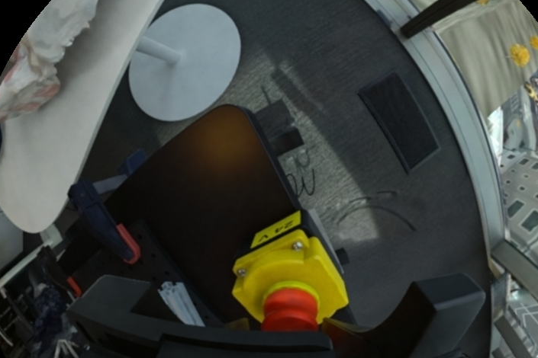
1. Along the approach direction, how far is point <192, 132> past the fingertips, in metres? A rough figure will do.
around 0.07m
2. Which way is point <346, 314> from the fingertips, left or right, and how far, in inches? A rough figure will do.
3in to the right
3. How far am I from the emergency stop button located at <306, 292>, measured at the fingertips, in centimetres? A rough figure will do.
around 3cm
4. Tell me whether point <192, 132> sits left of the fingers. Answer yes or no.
yes
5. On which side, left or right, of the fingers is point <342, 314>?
right
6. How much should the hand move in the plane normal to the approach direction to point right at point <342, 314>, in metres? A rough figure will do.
0.07m to the right / 0.08m down
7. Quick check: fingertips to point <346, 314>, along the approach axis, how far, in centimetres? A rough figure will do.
around 7cm
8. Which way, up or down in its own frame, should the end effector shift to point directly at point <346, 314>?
down
